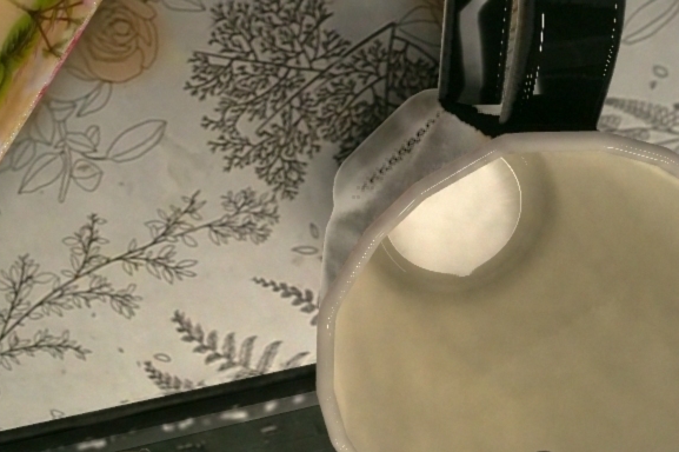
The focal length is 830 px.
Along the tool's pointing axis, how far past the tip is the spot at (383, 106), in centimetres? 14.2 cm.
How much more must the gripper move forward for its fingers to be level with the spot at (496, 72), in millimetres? 124 mm.
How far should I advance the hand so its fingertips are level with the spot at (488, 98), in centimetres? 12.2 cm.
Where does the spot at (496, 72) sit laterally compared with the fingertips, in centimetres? Right by 4.4 cm.
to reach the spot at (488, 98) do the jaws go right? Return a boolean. True
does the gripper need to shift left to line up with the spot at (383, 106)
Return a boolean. False
